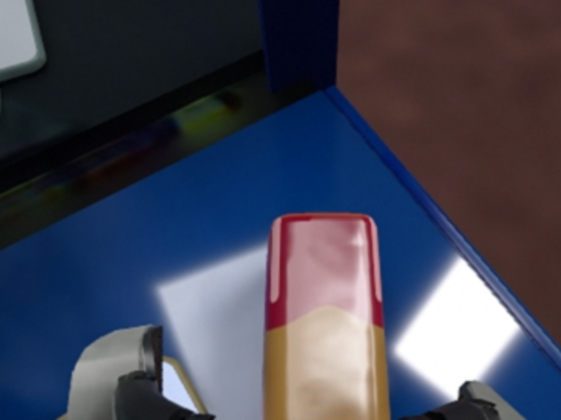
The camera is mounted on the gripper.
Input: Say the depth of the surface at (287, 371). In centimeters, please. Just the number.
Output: 20.1
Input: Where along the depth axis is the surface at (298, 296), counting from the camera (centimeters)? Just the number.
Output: 21.5
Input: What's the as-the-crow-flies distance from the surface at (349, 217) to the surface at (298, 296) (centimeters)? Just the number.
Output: 4.6
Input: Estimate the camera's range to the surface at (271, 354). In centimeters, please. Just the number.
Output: 20.7
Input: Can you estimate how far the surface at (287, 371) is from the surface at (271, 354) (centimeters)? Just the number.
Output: 1.1
